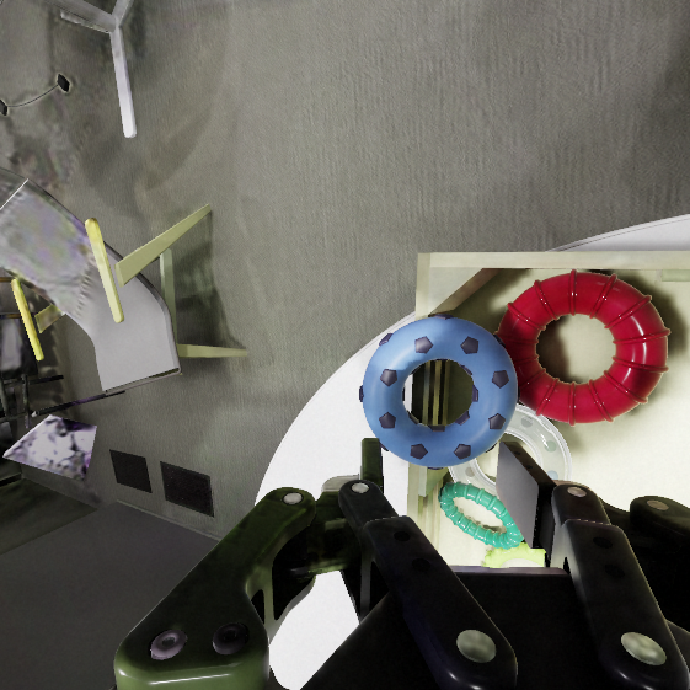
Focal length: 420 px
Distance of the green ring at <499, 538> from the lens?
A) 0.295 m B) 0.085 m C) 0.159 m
A
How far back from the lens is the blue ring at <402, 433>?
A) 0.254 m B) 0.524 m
A
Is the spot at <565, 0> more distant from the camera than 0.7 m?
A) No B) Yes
B
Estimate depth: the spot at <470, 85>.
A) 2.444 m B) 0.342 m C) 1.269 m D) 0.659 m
C
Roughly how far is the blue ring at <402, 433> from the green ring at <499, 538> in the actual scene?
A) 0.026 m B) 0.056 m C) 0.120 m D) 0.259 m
C
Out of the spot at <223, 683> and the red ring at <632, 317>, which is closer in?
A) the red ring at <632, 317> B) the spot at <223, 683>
B
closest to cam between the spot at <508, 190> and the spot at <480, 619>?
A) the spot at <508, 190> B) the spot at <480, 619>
B
